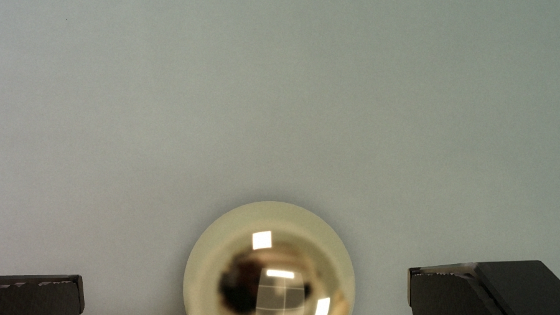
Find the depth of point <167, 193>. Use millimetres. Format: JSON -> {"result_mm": 137}
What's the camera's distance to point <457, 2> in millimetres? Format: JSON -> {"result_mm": 134}
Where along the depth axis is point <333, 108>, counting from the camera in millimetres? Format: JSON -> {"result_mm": 136}
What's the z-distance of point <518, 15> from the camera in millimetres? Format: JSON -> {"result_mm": 134}
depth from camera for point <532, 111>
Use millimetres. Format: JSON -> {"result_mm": 137}
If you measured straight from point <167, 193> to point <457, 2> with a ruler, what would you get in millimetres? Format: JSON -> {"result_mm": 69}
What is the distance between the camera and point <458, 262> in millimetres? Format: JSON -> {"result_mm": 140}
